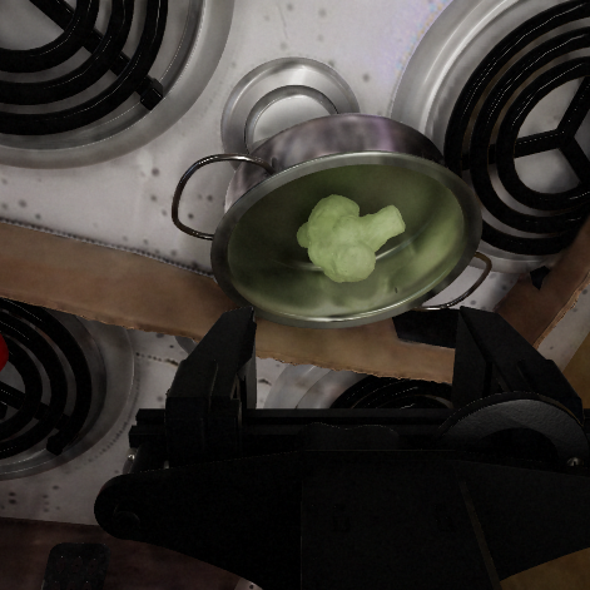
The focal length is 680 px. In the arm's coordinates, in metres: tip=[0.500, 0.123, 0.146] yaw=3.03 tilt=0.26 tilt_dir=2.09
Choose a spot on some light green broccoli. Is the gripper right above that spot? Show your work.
Light green broccoli: at (353, 239)
Going straight down, the gripper lands at: (304, 204)
Gap right in the image ~ 0.013 m
Gap up in the image ~ -0.004 m
Image right, in the arm's axes = (cos(yaw), sin(yaw)) = (cos(3.03), sin(3.03)) = (-0.994, 0.111)
Image up, in the arm's axes = (-sin(yaw), cos(yaw)) = (-0.111, -0.994)
Move = gap right * image right + gap up * image up = 0.013 * (-0.994, 0.111) + (-0.004) * (-0.111, -0.994) = (-0.012, 0.005) m
New position = tip + move = (0.500, 0.123) + (-0.012, 0.005) = (0.488, 0.128) m
Length of the move = sqrt((-0.012)**2 + 0.005**2) = 0.013 m
Lined up (within 0.02 m)? 0.013 < 0.02, so yes
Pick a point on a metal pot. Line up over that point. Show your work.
Metal pot: at (372, 158)
Going straight down, the gripper lands at: (304, 204)
Gap right in the image ~ 0.013 m
Gap up in the image ~ 0.035 m
Image right, in the arm's axes = (cos(yaw), sin(yaw)) = (cos(3.03), sin(3.03)) = (-0.994, 0.111)
Image up, in the arm's axes = (-sin(yaw), cos(yaw)) = (-0.111, -0.994)
Move = gap right * image right + gap up * image up = 0.013 * (-0.994, 0.111) + 0.035 * (-0.111, -0.994) = (-0.017, -0.033) m
New position = tip + move = (0.500, 0.123) + (-0.017, -0.033) = (0.483, 0.090) m
Length of the move = sqrt((-0.017)**2 + (-0.033)**2) = 0.037 m
Lined up to begin with (within 0.02 m)? 0.037 >= 0.02, so no
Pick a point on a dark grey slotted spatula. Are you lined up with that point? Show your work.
Dark grey slotted spatula: at (84, 578)
Going straight down, the gripper lands at: (304, 204)
Gap right in the image ~ -0.105 m
Gap up in the image ~ -0.160 m
Image right, in the arm's axes = (cos(yaw), sin(yaw)) = (cos(3.03), sin(3.03)) = (-0.994, 0.111)
Image up, in the arm's axes = (-sin(yaw), cos(yaw)) = (-0.111, -0.994)
Move = gap right * image right + gap up * image up = -0.105 * (-0.994, 0.111) + (-0.160) * (-0.111, -0.994) = (0.122, 0.147) m
New position = tip + move = (0.500, 0.123) + (0.122, 0.147) = (0.622, 0.270) m
Length of the move = sqrt(0.122**2 + 0.147**2) = 0.191 m
Lined up (within 0.02 m)? 0.191 >= 0.02, so no
